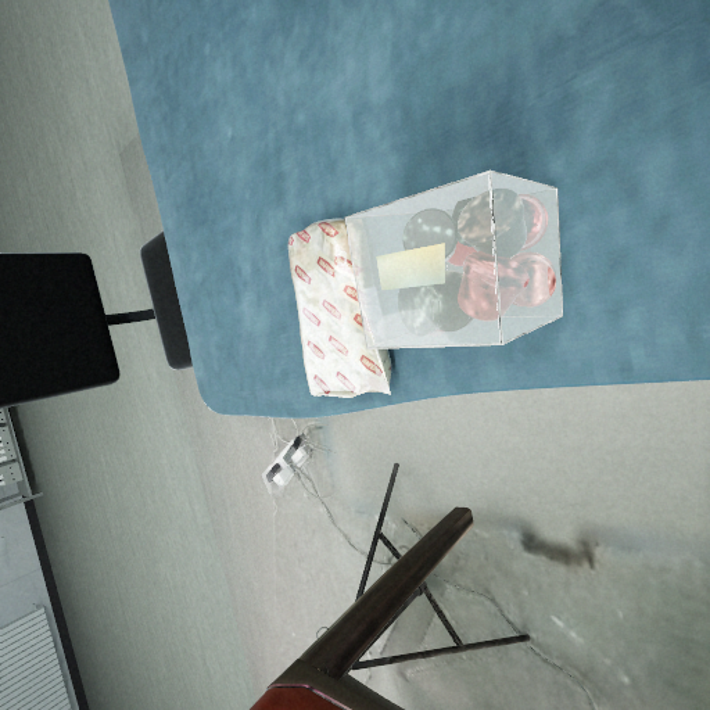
How far back from the lens is the clear box at (508, 254)? (in centimetres) Reply in plain English.

The distance between the lens and the clear box at (508, 254) is 20.8 centimetres.

Please report the distance between the lens and pixel (509, 53). (in centimetres) Reply in plain English.

Measured from the camera, pixel (509, 53) is 27.8 centimetres away.

Please identify which of pixel (664, 315) and pixel (427, 438) is nearest the camera. Reply in plain English.

Looking at pixel (664, 315) and pixel (427, 438), what sits nearer the lens is pixel (664, 315).

How far is pixel (452, 56) from where the picture was taken? (in centimetres) Reply in plain English.

Looking through the camera, pixel (452, 56) is about 30.1 centimetres away.

